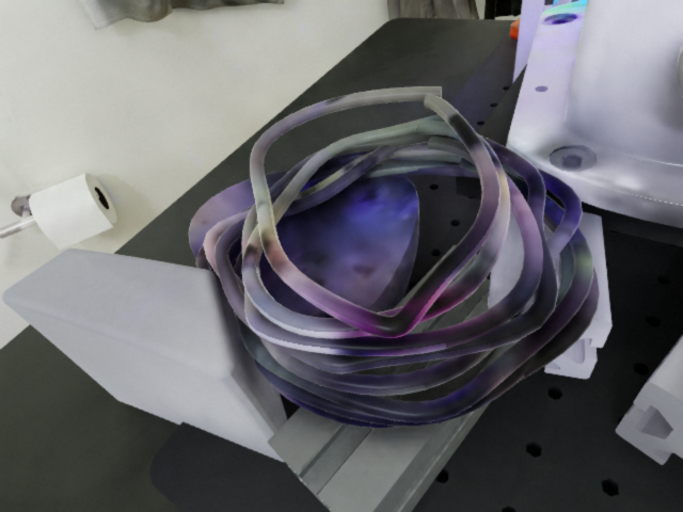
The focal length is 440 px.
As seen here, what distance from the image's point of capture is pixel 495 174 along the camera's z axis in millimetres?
138

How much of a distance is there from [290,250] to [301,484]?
9.5 cm

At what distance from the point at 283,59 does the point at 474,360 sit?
0.888 meters

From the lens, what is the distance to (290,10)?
0.833 metres

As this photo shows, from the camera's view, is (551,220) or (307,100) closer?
(551,220)

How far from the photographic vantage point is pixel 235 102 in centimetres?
89.9

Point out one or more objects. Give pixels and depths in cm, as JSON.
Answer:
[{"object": "coil", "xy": [302, 342], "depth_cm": 12.3}, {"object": "toilet roll", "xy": [65, 226], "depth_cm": 78.8}]

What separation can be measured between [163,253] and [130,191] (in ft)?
2.324

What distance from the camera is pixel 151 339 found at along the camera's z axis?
139 mm

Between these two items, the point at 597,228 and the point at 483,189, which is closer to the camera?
the point at 483,189

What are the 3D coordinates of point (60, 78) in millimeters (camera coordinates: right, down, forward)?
(-481, -304, 747)

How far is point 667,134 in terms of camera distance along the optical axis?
5.98 inches

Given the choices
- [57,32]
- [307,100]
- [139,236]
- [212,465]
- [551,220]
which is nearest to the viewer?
[551,220]

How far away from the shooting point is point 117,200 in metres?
0.922

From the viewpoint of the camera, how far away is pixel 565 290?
138 millimetres

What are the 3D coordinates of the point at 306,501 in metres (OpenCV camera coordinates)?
(-0.013, 0.094, 0.167)

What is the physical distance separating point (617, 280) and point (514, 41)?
0.903 ft

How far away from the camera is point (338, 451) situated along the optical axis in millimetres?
146
